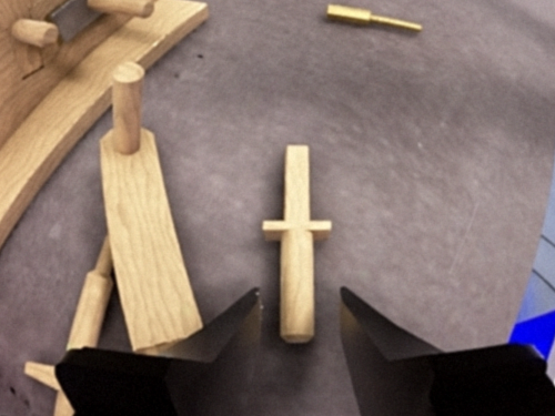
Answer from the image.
How far laterally do the gripper fingers have to travel to be aligned with the spot at x=503, y=105?
14.6 centimeters to the right, approximately.
How far to the side of the end effector does the starting peg @ x=293, y=281 lie?
0.3 centimeters to the left, approximately.
how far forward along the approach axis is the grey metal bracket @ x=118, y=1 relative to the finger tips
8.4 centimeters from the fingertips.
The grey metal bracket @ x=118, y=1 is on the left or the right of the end effector?
Confirmed: left.
Calculate the gripper-frame translation, excluding approach, that aligns the gripper with the spot at x=543, y=173.
The offset is 15.9 centimeters to the right and 4.5 centimeters up.
Report fingertip-to-pin @ x=344, y=16 range.
The gap is 21.7 centimeters.
